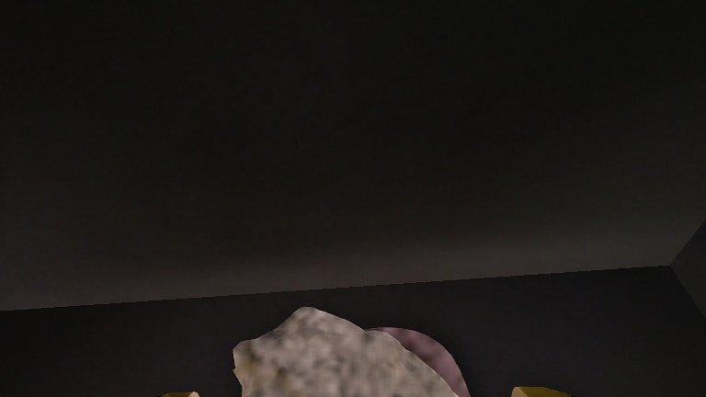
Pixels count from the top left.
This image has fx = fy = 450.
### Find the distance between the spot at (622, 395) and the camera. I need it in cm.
It's 11.4 cm away.

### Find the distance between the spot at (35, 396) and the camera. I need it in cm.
It's 11.9 cm away.

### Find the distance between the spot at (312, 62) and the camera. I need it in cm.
It's 8.5 cm away.

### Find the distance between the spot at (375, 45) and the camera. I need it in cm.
It's 8.3 cm away.

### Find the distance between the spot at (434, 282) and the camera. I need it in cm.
It's 14.0 cm away.

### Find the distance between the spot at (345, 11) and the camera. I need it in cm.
It's 7.8 cm away.

